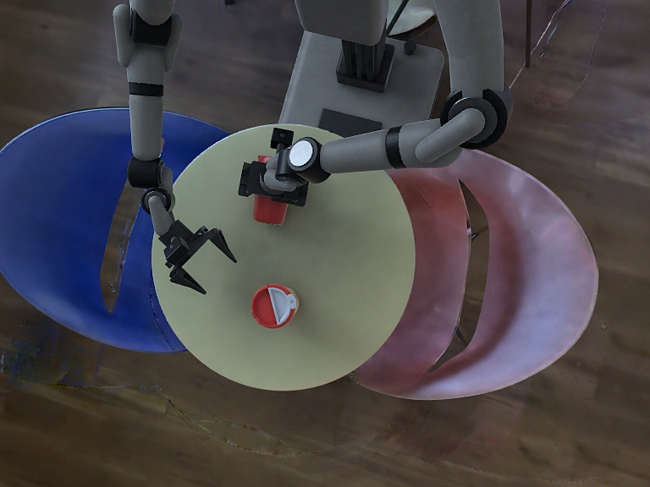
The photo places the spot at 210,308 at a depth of 113.9 centimetres.
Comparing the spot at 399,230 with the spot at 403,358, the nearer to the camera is the spot at 399,230.
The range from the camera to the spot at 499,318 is 122.2 centimetres.
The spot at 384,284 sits 110.6 centimetres from the camera.
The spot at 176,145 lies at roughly 134.3 centimetres from the camera.
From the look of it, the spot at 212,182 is 115.5 centimetres from the camera.
